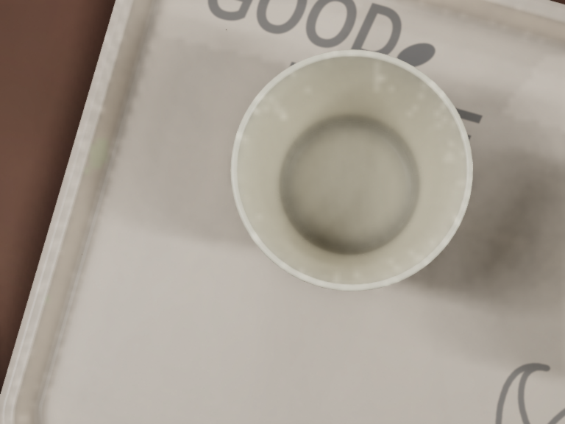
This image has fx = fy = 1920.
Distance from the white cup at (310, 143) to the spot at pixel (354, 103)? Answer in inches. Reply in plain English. Somewhere around 1.1 inches.
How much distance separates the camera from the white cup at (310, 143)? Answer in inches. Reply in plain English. Roughly 27.5 inches.
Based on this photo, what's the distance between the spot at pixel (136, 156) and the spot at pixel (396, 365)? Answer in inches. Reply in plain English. I get 4.8 inches.
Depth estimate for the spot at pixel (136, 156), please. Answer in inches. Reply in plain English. Roughly 27.8 inches.
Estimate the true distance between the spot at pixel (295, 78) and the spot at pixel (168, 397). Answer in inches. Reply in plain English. I'd say 5.5 inches.
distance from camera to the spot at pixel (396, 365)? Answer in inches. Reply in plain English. About 27.5 inches.
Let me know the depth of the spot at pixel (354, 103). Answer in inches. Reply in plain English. It's roughly 26.7 inches from the lens.
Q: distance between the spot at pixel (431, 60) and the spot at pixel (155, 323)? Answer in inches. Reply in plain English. Around 5.5 inches.
